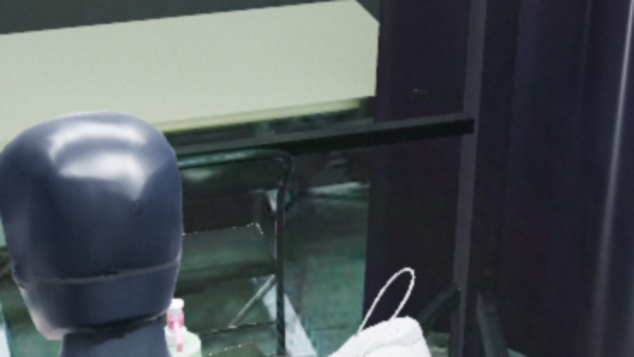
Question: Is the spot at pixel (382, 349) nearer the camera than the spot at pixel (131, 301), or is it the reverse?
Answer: spot at pixel (131, 301)

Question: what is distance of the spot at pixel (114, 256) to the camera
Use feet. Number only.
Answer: 4.1

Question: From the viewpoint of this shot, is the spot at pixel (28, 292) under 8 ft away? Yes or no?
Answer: yes

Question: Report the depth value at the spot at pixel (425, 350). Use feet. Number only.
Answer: 5.8

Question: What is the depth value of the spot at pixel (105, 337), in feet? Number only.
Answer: 4.3

